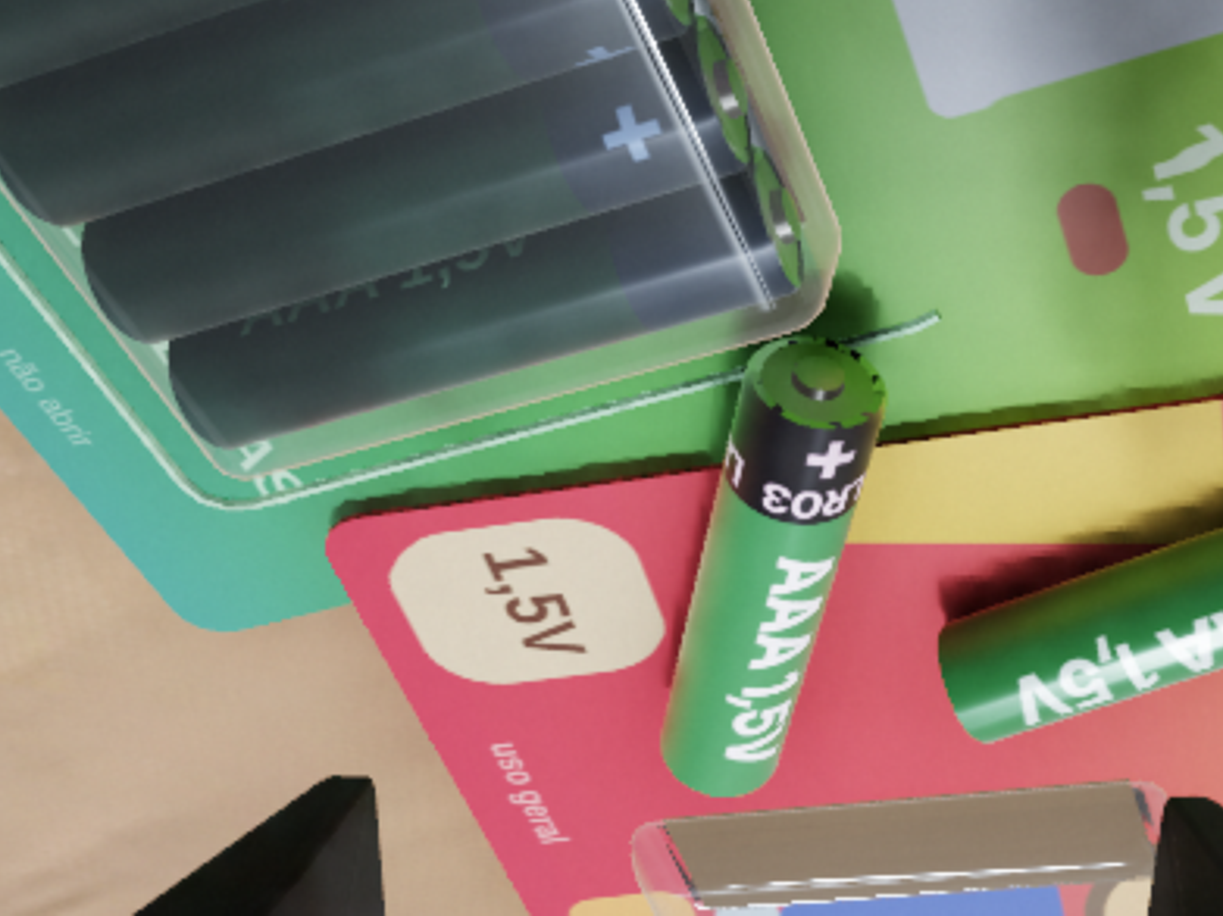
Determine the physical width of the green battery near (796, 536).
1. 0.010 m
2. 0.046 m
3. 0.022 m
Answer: 1
